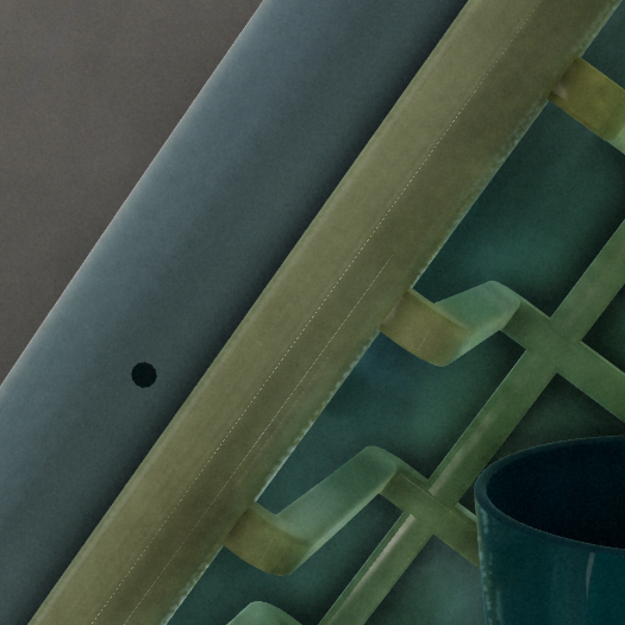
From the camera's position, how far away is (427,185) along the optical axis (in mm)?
157

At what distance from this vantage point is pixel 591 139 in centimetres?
22.1

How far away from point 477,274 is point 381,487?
0.03 m

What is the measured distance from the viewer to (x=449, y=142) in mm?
156

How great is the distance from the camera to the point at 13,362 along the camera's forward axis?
0.28 metres

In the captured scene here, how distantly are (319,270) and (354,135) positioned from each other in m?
0.01

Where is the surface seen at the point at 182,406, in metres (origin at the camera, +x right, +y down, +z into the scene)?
(-0.012, 0.009, 0.166)

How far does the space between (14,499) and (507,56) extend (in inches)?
2.50

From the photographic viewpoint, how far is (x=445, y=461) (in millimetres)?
219

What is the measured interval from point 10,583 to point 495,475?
0.188 ft

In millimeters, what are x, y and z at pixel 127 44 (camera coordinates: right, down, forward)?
(-27, -39, 270)

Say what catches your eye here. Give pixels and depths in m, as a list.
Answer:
- yellow green dish basket (250, 416): 0.161 m

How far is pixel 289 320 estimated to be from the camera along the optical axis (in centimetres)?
16.0

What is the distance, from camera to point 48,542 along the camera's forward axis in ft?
0.58

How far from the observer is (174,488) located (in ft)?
0.53
